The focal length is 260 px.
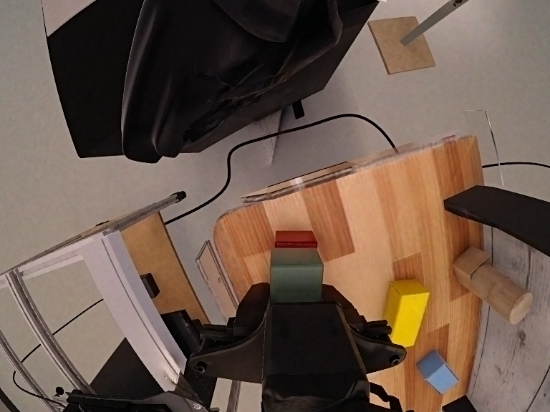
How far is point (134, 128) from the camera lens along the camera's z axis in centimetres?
21.9

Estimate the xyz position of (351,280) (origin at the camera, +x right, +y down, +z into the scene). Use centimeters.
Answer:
(6.7, 6.4, 21.7)

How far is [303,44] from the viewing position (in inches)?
8.42

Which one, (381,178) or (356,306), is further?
(356,306)

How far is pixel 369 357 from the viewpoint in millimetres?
101

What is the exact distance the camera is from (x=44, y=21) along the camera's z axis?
204mm

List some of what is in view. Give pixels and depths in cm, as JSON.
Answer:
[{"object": "blue block", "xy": [437, 371], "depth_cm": 20.9}, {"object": "natural wood cube", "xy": [474, 259], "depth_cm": 19.3}]

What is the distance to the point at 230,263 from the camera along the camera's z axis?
215 mm

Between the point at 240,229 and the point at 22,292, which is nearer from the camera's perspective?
the point at 240,229

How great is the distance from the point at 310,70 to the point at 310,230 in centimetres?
32.3

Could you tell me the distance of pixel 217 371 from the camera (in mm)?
103

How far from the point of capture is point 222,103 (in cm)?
26.8

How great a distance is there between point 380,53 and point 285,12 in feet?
2.085

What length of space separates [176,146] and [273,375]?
0.330 meters

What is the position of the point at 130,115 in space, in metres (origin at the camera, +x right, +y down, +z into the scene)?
(-0.131, -0.082, 0.205)

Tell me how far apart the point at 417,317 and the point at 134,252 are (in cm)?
63.7

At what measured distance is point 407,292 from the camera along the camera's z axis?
0.632ft

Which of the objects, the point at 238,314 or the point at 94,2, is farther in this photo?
the point at 94,2
